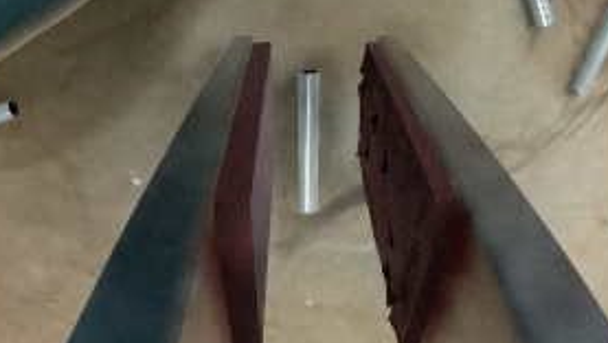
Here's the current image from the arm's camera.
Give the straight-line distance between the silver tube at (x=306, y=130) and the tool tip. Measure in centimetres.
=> 1.8 cm.
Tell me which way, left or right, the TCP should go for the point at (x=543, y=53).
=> Right.
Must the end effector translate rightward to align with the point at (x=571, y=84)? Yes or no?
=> Yes.
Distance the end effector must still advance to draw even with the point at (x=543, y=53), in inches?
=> 0.8 in.
